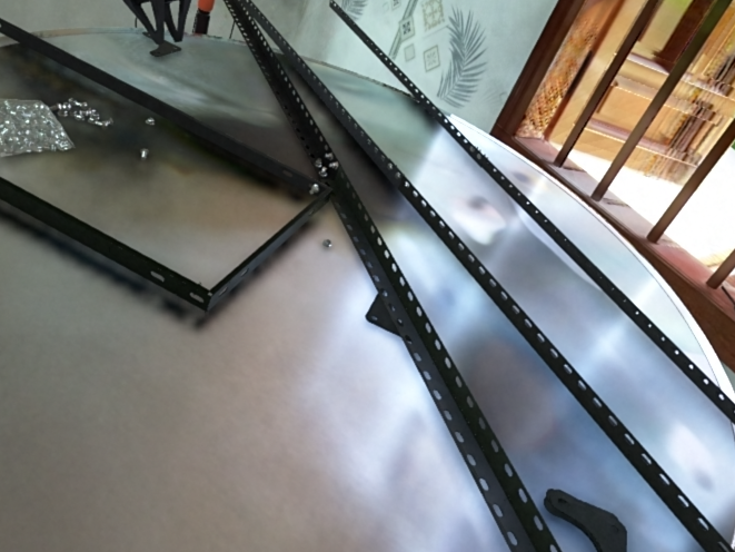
In this image, the depth of pixel x=91, y=118 is roughly 0.79 m.
From the camera, pixel x=456, y=140 is more distant than pixel x=323, y=197 by 0.37 m.
Pixel x=291, y=99 has a depth from the camera of 1.05 m.
